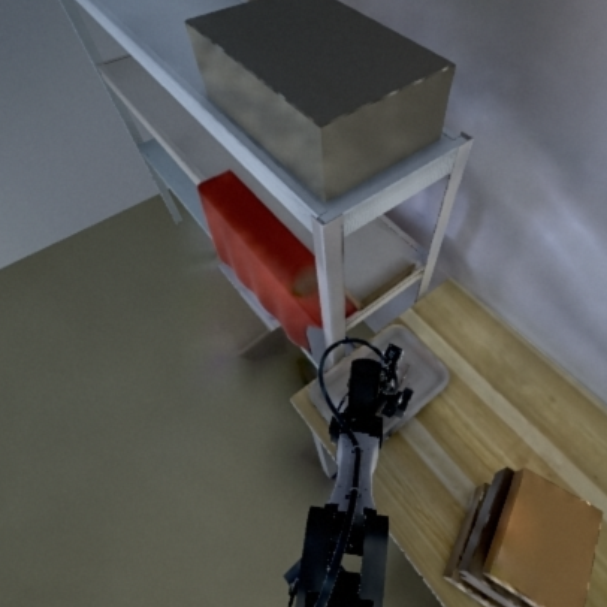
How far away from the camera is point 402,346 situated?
1.006 metres

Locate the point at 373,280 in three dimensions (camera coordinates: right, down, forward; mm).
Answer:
(176, -60, 959)

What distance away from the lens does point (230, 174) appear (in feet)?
3.949

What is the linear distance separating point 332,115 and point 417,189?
0.799ft

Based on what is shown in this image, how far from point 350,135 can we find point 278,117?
0.121m

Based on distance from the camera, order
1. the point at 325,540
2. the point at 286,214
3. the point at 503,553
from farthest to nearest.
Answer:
the point at 286,214, the point at 503,553, the point at 325,540

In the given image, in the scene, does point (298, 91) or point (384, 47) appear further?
point (384, 47)

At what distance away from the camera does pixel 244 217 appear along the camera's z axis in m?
1.103

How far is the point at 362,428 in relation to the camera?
0.637 meters

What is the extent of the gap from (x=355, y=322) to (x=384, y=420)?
239 millimetres

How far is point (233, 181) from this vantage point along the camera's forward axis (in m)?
1.185

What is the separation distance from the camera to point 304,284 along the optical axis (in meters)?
0.964

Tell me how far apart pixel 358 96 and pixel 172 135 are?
3.175 ft

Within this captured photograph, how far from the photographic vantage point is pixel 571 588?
1.627 ft

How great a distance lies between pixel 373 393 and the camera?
2.226 feet

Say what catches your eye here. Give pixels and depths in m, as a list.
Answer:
- brown carton [500, 485]: 0.607 m
- orange box [550, 531]: 0.530 m
- red rectangular block [277, 259]: 1.014 m

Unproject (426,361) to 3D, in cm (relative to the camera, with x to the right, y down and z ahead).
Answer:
(31.6, 14.4, 97.4)

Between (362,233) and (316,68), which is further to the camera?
(362,233)
